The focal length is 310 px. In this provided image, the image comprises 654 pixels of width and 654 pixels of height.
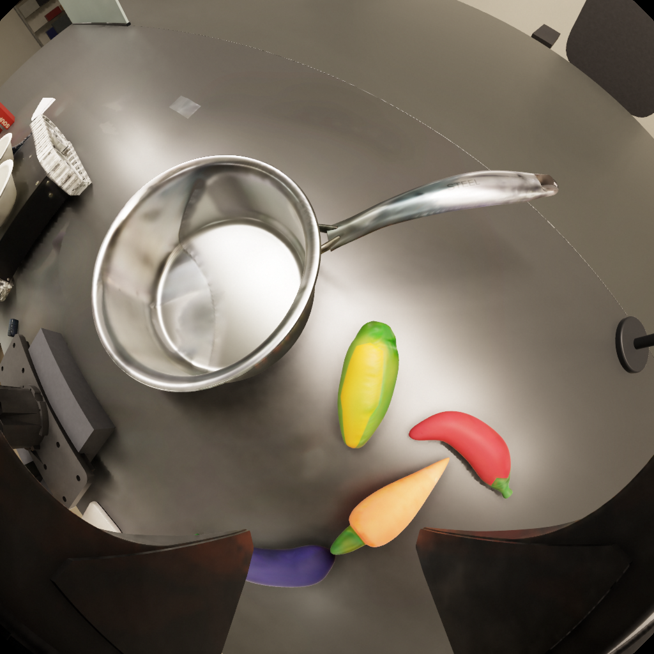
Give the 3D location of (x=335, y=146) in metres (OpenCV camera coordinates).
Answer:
(0.010, -0.202, 0.305)

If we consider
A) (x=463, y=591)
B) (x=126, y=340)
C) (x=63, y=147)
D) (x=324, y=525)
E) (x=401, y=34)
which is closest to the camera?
(x=463, y=591)

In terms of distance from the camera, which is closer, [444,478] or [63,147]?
[444,478]

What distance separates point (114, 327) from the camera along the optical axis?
19.5 cm

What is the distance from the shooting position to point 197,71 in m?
0.359

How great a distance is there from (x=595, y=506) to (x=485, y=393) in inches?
8.69

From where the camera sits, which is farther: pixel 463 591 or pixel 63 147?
pixel 63 147

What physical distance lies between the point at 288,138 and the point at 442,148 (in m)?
0.180

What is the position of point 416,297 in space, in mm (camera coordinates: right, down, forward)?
(80, -26, 267)

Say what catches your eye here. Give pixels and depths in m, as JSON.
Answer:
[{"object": "orange carrot", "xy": [398, 504], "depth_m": 0.199}, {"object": "red chilli", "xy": [492, 463], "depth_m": 0.206}, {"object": "purple eggplant", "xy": [308, 566], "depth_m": 0.191}, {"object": "silver pan", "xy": [208, 320], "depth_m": 0.265}]

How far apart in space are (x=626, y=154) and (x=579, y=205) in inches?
11.09

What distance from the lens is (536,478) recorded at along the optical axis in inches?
8.94

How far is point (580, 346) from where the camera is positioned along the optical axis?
251 millimetres

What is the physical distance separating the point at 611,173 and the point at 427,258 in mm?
409

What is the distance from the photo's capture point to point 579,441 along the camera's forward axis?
23.1 centimetres

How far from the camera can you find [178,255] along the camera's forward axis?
28.0 centimetres

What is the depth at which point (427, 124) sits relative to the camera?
312mm

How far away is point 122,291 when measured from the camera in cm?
22.3
